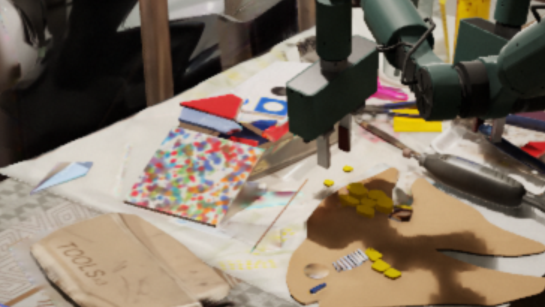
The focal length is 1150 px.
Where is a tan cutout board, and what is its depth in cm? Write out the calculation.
Location: (440, 228)
Edges: (296, 248), (534, 239)
Size in the image = √((534 - 296)² + (248 - 239)²) = 238 px
True size ≈ 31.3 cm
Distance = focal length × true size / size in the image = 1150 × 31.3 / 238 = 151.2 cm
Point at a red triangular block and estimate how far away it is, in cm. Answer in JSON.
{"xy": [216, 108], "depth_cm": 166.7}
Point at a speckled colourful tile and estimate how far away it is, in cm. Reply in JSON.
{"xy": [207, 192], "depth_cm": 156.0}
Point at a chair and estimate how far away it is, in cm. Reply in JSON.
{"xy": [156, 71], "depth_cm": 198.8}
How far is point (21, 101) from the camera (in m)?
2.807
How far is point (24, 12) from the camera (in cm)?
277.2
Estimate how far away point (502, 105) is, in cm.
120.3
